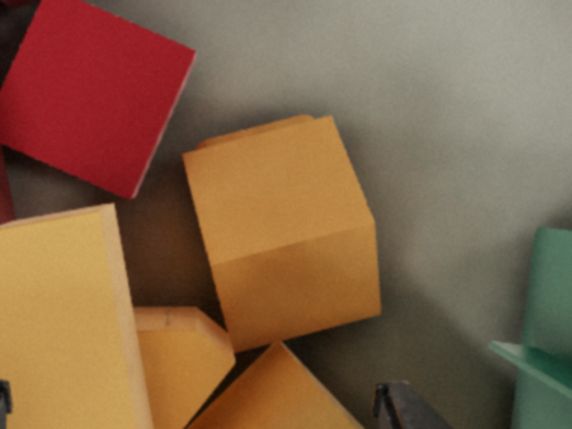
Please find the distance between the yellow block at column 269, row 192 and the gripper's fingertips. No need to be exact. 8 centimetres
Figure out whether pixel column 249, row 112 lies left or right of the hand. right
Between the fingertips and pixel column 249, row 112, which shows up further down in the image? the fingertips
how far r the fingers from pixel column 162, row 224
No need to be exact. 10 centimetres
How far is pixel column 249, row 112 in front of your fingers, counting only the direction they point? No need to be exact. 10 centimetres
